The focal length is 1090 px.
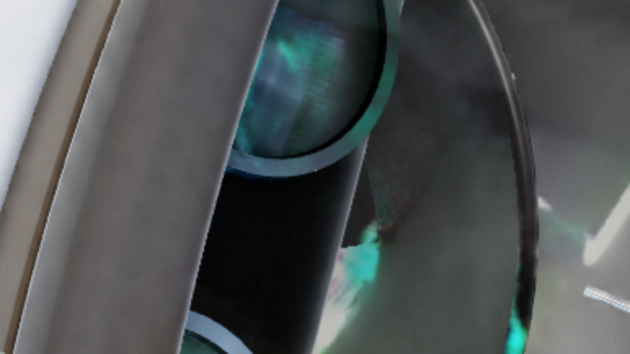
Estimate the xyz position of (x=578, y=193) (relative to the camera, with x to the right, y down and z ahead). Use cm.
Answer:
(5.8, 0.4, 23.9)

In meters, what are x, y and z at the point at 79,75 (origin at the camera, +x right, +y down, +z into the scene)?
(-0.023, -0.010, 0.107)

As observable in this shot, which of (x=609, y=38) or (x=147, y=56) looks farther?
(x=609, y=38)

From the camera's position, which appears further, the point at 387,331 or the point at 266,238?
the point at 387,331

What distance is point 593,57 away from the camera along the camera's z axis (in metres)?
0.247

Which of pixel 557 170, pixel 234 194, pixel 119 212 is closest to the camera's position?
pixel 119 212

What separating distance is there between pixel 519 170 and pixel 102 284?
0.110m

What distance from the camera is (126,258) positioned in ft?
0.297

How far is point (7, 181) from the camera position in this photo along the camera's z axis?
0.370 feet

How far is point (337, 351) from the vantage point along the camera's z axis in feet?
0.722

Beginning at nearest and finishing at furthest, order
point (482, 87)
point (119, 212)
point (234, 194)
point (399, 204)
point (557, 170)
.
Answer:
point (119, 212), point (234, 194), point (482, 87), point (399, 204), point (557, 170)

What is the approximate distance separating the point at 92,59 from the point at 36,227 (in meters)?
0.017

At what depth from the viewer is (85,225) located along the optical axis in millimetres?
91

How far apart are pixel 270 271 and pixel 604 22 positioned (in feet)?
0.416

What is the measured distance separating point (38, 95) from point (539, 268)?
14.6cm

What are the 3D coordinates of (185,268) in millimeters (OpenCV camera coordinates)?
(-11, 8, 94)

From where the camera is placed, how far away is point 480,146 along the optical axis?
0.196 m

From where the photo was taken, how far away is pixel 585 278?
0.235 meters

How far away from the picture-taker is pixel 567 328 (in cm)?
23.2

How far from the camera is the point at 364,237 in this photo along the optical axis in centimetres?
22.4

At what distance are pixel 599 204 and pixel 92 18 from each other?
155 millimetres

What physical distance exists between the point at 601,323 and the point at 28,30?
0.156 m
